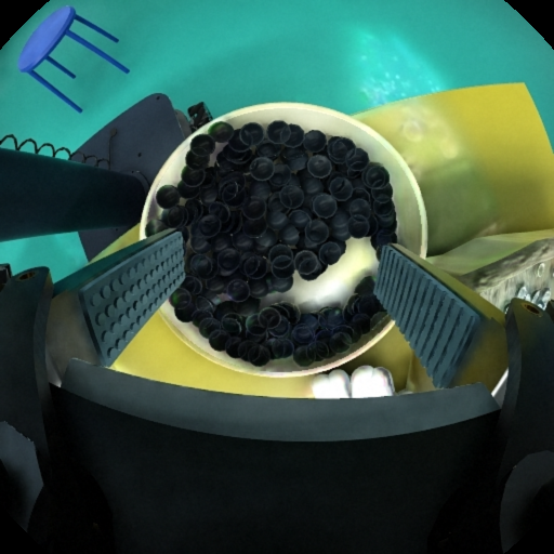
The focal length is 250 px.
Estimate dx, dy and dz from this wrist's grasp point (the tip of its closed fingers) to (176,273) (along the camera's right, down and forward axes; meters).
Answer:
(-0.043, 0.009, -0.017)

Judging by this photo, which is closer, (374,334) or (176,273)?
(176,273)

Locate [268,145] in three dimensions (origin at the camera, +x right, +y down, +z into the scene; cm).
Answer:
(-0.5, -8.5, 14.4)

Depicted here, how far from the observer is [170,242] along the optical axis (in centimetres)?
8.6

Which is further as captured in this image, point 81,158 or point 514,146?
point 81,158

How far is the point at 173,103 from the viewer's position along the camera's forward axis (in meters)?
0.789

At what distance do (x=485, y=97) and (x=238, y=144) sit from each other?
0.247 m

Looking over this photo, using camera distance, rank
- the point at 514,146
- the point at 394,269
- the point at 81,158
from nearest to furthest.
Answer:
the point at 394,269 < the point at 514,146 < the point at 81,158

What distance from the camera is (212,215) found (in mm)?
154

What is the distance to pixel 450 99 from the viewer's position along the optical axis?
138 mm

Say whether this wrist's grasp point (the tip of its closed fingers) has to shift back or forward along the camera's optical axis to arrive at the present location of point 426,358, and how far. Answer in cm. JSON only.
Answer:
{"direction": "back", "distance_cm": 5.5}

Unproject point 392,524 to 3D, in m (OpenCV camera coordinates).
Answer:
(0.008, 0.017, 0.010)

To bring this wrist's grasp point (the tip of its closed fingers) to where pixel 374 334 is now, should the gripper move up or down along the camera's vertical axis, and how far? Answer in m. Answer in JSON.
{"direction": "down", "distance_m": 0.051}

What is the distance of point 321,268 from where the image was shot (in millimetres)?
162

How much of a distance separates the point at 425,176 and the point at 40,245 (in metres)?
1.636

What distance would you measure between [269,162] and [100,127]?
4.047ft

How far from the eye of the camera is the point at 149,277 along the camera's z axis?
0.071 meters

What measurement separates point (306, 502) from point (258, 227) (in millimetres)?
154

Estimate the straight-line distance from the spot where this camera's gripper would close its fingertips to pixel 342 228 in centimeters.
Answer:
6.1

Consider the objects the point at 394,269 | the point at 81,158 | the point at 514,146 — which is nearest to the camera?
the point at 394,269

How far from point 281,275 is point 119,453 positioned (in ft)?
0.490

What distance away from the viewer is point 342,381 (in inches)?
6.82

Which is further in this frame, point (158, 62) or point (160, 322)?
point (158, 62)

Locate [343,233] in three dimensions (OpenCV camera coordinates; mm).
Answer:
(43, -28, 154)

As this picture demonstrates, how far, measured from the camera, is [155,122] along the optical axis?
0.563 metres

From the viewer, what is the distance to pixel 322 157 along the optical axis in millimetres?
143

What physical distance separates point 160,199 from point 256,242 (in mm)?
70
